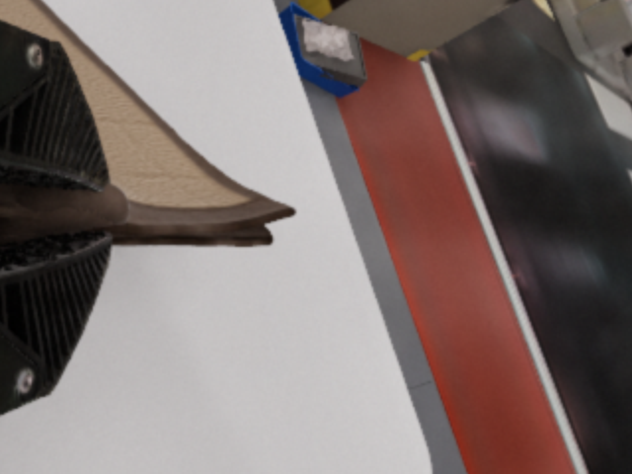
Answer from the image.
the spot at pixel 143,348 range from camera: 35.5 cm
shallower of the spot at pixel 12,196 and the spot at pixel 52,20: The spot at pixel 12,196
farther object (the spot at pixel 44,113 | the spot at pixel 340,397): The spot at pixel 340,397
